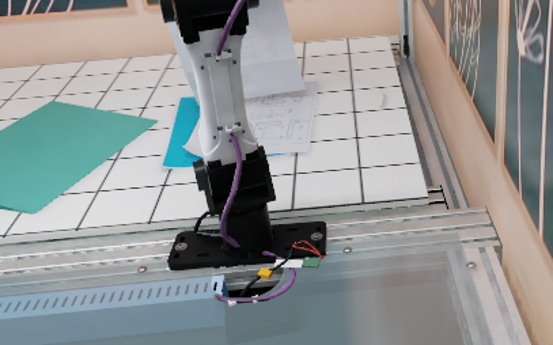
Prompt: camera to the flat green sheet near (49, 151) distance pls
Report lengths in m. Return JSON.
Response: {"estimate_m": 1.185}

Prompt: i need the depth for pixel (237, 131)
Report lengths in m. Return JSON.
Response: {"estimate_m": 0.764}

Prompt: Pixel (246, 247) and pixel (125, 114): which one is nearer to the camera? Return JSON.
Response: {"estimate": "pixel (246, 247)"}

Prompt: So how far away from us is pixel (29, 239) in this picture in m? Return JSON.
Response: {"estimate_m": 0.993}

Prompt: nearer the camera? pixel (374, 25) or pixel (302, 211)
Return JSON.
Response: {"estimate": "pixel (302, 211)"}

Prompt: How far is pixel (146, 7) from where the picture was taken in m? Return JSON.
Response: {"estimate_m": 1.541}

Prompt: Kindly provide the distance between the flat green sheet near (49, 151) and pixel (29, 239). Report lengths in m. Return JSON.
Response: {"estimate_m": 0.235}

